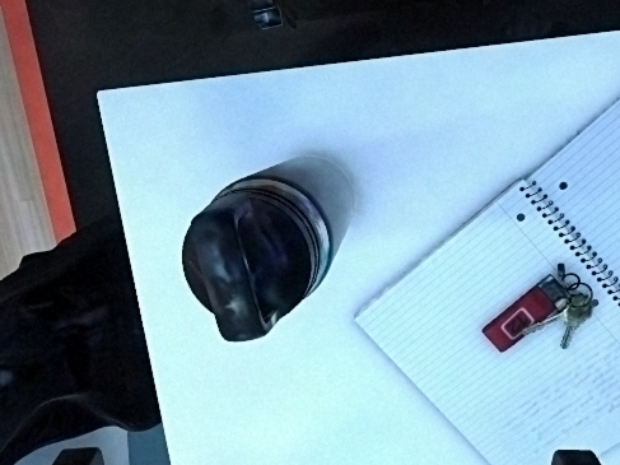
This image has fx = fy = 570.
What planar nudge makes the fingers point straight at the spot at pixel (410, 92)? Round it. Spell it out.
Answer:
right: seven centimetres / up: three centimetres
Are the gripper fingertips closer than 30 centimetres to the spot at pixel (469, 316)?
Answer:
no
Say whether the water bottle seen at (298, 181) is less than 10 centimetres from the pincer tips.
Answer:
no
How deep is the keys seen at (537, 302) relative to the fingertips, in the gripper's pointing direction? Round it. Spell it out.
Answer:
thirty-seven centimetres
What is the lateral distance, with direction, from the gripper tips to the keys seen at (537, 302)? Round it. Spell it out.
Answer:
right: twenty centimetres
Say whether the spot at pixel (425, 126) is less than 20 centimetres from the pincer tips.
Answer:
no
